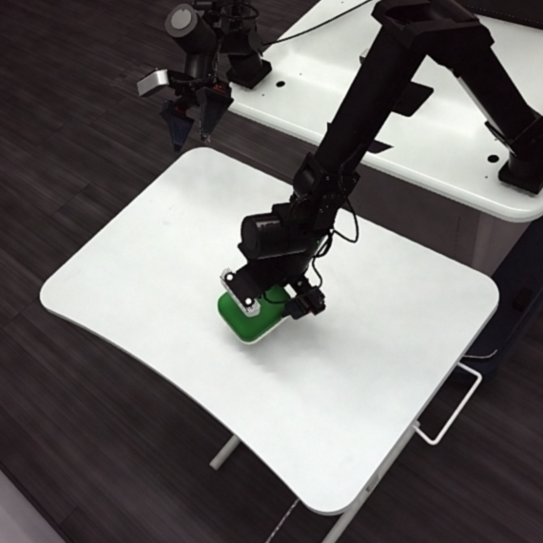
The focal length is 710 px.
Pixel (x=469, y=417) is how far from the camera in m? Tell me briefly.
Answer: The z-distance from the camera to pixel (x=469, y=417) is 1.71m.
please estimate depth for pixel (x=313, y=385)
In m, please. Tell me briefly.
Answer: The camera depth at pixel (x=313, y=385) is 1.10m.
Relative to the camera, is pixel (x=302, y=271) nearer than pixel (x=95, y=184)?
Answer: yes
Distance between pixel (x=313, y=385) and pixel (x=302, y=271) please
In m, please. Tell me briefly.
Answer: Between pixel (x=313, y=385) and pixel (x=302, y=271), the distance is 0.19m.
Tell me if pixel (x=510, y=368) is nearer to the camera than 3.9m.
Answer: yes
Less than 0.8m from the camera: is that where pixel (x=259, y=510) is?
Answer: no
